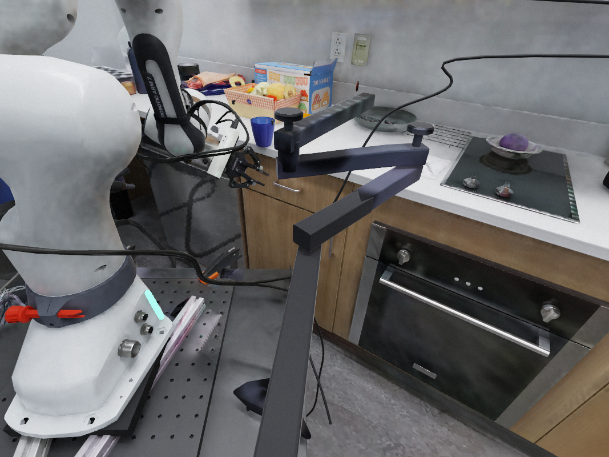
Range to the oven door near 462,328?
90.2 centimeters
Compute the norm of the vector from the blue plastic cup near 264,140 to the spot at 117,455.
81.9 centimeters
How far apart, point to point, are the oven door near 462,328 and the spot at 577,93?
86.5 centimeters
